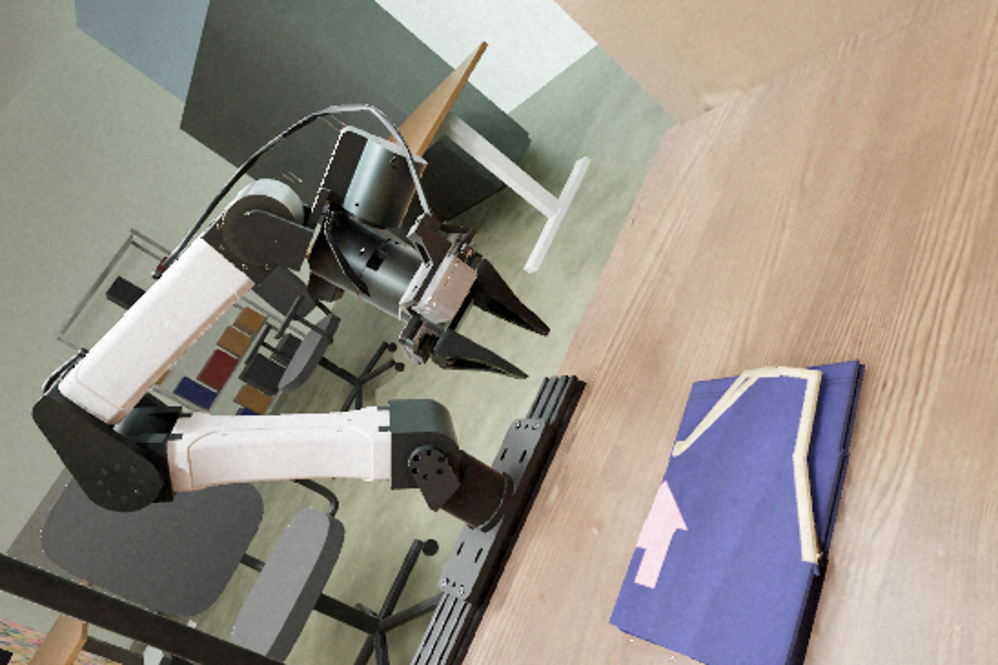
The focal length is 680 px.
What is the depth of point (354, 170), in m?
0.54
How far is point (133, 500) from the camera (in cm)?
59.0
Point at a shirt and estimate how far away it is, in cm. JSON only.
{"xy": [738, 603], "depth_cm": 42.6}
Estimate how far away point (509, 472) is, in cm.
71.7
